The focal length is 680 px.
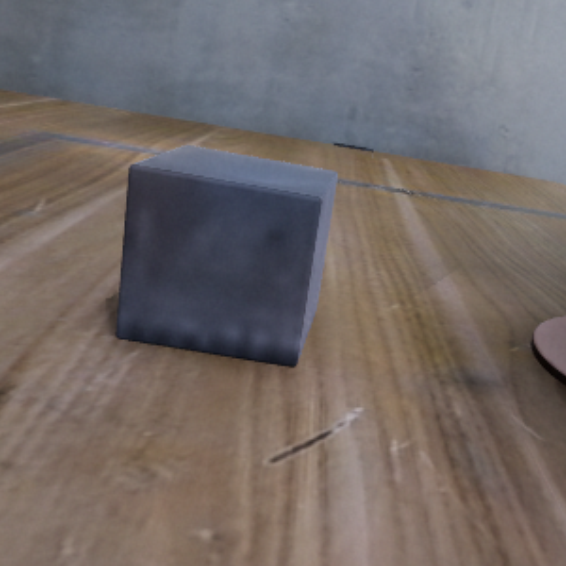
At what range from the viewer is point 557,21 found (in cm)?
69.0

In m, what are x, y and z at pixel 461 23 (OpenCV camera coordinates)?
(0.191, -0.280, 0.700)

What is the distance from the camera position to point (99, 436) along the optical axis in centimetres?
16.9

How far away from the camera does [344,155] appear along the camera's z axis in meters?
0.674

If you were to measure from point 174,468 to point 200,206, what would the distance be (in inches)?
2.96

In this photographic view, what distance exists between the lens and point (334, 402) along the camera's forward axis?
194 mm

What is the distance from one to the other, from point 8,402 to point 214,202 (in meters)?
0.071

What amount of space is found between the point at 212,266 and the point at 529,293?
17.7 cm

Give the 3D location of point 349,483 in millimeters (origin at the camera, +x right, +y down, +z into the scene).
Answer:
(16, 46, 159)

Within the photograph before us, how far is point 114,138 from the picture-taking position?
56.5 cm

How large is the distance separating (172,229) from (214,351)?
39 mm

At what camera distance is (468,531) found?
0.479 ft

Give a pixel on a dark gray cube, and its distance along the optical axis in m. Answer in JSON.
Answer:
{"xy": [225, 214], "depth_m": 0.200}

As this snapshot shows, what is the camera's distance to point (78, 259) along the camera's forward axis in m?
0.283

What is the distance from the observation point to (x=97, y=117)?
0.661 metres

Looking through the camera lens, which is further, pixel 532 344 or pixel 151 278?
pixel 532 344
